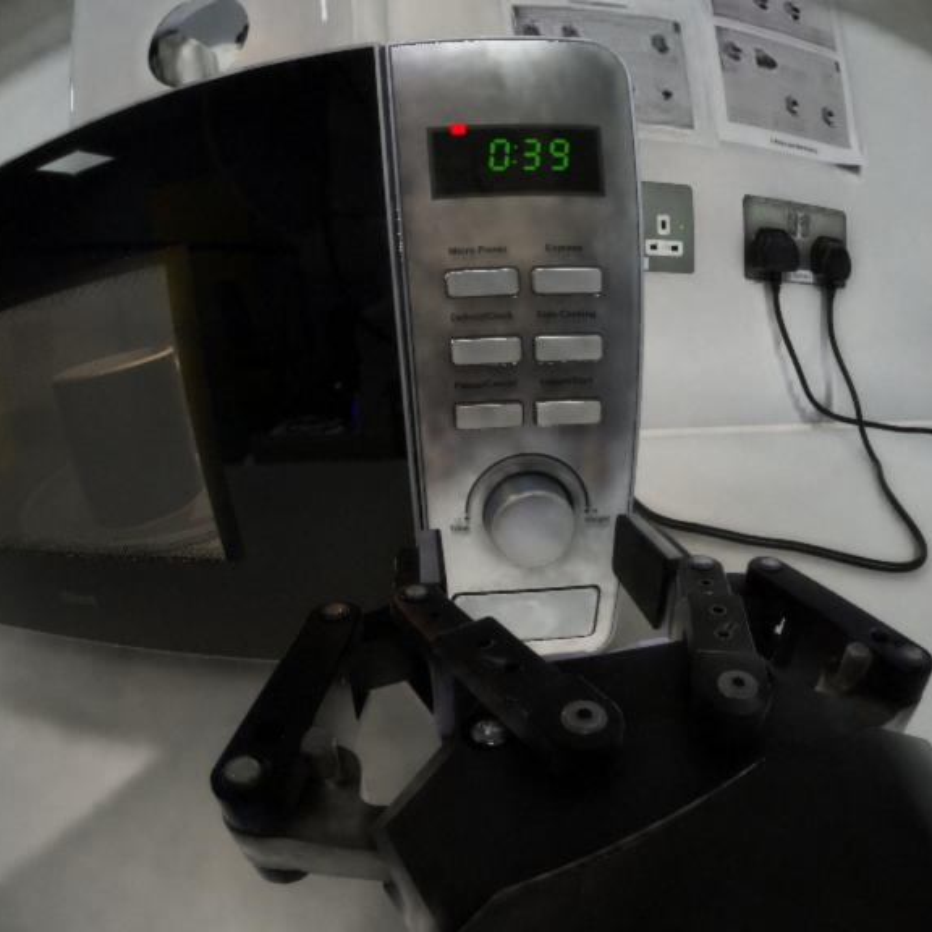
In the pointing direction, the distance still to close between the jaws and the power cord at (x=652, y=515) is 15.1 centimeters.
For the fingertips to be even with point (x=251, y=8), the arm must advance 17.3 centimeters.
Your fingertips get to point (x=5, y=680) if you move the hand 27.3 centimeters to the left, 10.4 centimeters down and 2.3 centimeters forward.
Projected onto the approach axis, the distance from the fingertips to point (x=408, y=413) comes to 1.8 centimeters.
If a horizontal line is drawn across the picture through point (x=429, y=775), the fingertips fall above it.
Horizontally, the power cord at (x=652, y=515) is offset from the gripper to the right.
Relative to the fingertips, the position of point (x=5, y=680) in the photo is lower.
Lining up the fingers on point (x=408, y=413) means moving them 3.8 centimeters to the left and 4.0 centimeters up.
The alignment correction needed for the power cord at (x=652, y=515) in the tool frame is 12.6 centimeters to the right and 5.1 centimeters down.
